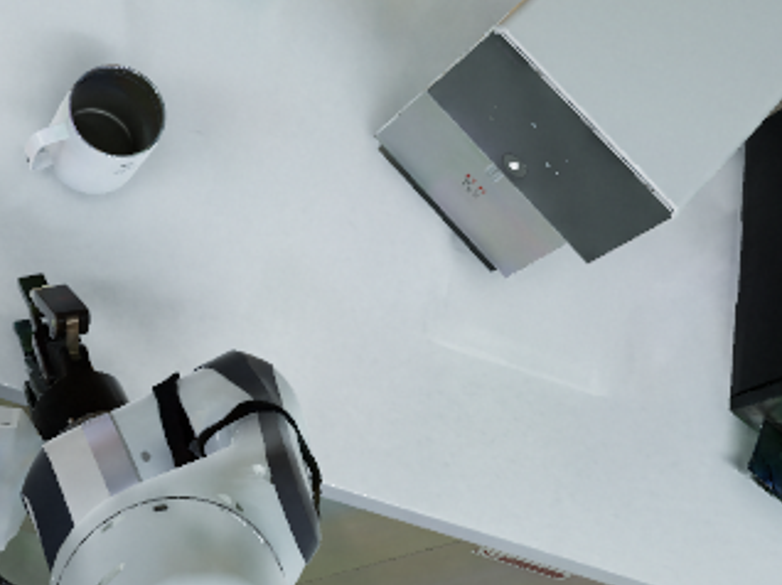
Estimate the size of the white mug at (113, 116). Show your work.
Physical size ≈ 11.7 cm
Edge pixels: (61, 179), (147, 76)
Size in pixels = √((147 − 61)² + (179 − 76)²) = 134 px
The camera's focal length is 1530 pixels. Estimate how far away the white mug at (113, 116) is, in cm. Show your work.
Depth = focal length × physical size / size in pixels = 1530 × 11.7 / 134 = 133.6 cm
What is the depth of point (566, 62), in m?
1.051
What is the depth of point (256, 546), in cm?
67.7
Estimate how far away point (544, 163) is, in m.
1.102
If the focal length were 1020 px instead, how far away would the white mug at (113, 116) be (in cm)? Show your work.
Depth = focal length × physical size / size in pixels = 1020 × 11.7 / 134 = 89.1 cm
